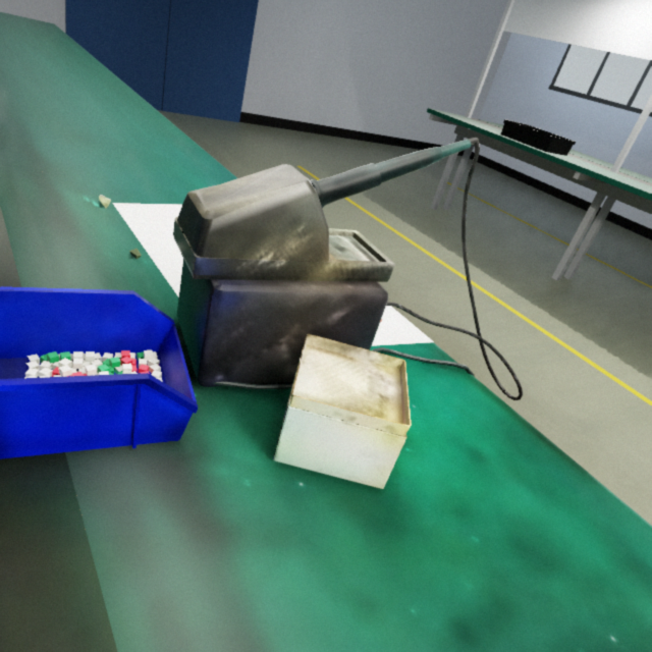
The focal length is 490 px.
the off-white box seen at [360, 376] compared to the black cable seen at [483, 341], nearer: The off-white box.
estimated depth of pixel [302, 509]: 31.7cm.
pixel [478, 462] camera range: 40.0cm.
